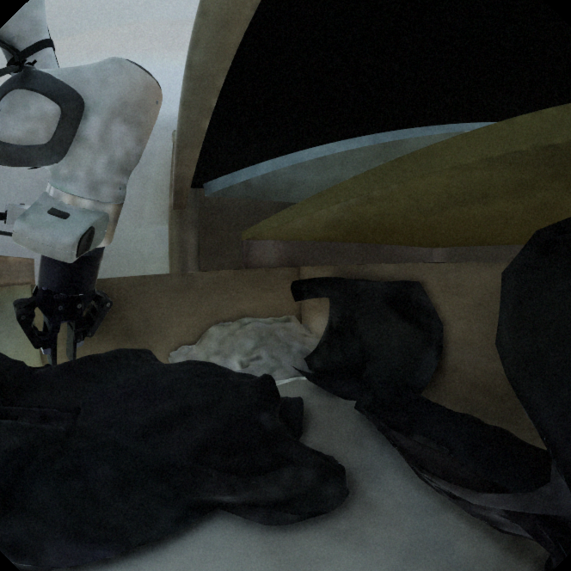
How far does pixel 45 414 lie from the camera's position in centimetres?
11.5

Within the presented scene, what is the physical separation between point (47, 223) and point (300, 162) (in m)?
0.336

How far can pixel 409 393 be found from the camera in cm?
19.6

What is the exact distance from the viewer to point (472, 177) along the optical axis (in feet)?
0.353

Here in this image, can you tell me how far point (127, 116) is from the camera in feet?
0.548

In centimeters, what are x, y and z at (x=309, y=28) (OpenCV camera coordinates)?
(1.7, -18.9, 13.1)

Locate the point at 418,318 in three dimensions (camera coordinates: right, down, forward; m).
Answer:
(0.119, 0.029, 0.217)

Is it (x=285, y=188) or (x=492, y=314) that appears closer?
(x=492, y=314)

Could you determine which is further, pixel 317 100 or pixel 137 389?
pixel 317 100

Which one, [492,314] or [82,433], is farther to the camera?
[492,314]

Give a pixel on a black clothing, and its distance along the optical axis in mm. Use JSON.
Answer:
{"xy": [97, 475], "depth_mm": 92}

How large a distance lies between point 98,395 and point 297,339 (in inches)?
10.52

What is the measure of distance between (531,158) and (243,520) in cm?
22.9

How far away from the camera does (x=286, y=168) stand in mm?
393

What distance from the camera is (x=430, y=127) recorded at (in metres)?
0.260

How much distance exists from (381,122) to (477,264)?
0.704ft

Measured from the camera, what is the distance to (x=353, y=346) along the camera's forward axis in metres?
0.300

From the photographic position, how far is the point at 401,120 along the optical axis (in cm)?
26.0
